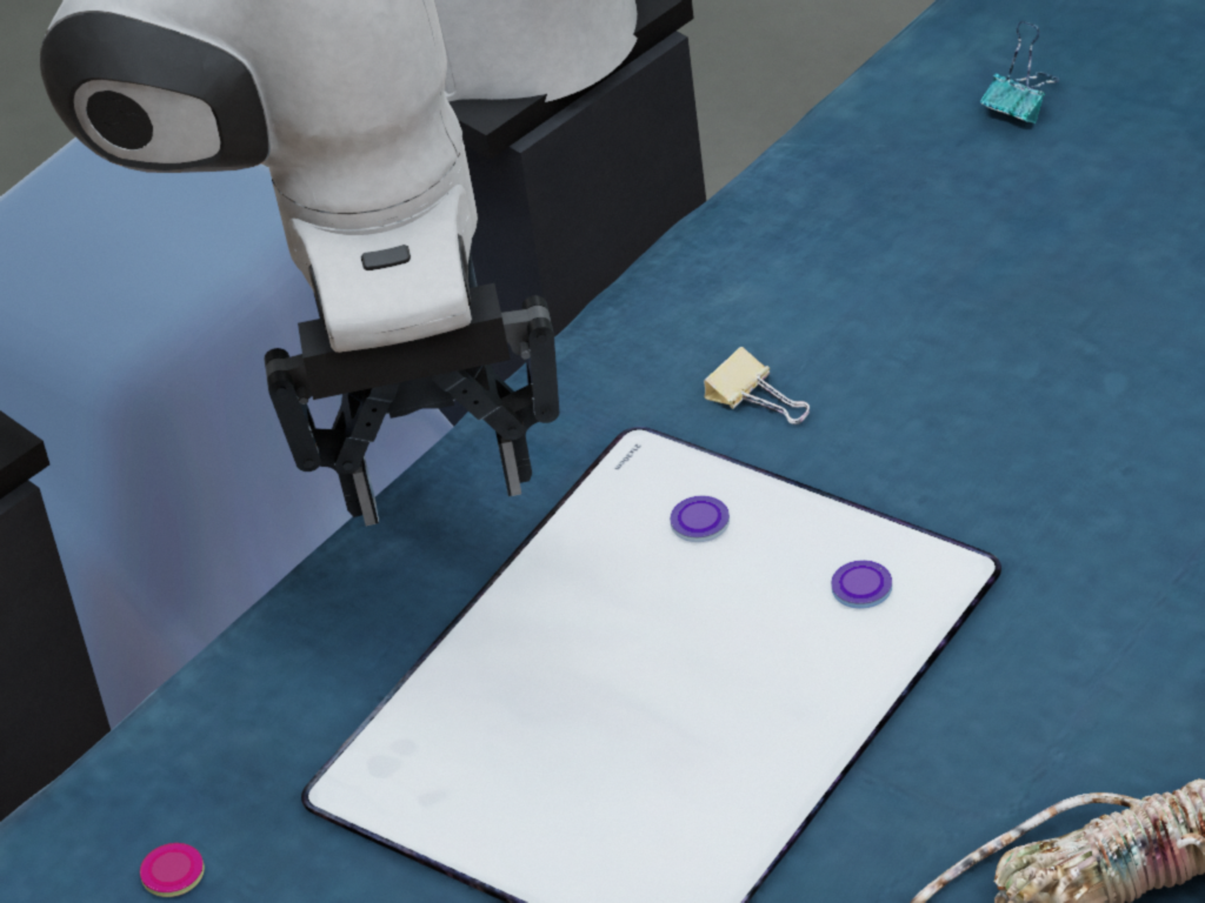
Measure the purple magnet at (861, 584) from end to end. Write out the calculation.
Physical span ~ 3.0 cm
Edge pixels: (830, 584), (891, 584)
Span in pixels = 891 - 830 = 61 px
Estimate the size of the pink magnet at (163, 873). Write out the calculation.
Physical span ~ 3.1 cm
Edge pixels: (143, 884), (201, 855)
Span in pixels = sqrt((201 - 143)**2 + (884 - 855)**2) = 65 px
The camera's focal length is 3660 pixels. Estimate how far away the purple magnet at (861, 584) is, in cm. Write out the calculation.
Depth = focal length * physical span / span in pixels = 3660 * 3.0 / 61 = 180.0 cm
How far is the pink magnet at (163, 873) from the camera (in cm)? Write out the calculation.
Depth = focal length * physical span / span in pixels = 3660 * 3.1 / 65 = 174.6 cm
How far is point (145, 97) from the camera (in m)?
1.586
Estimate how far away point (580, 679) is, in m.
1.811
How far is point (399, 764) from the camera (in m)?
1.782
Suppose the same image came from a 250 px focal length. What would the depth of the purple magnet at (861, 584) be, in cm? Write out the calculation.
Depth = focal length * physical span / span in pixels = 250 * 3.0 / 61 = 12.3 cm
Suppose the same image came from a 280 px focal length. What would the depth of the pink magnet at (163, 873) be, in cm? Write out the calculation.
Depth = focal length * physical span / span in pixels = 280 * 3.1 / 65 = 13.4 cm
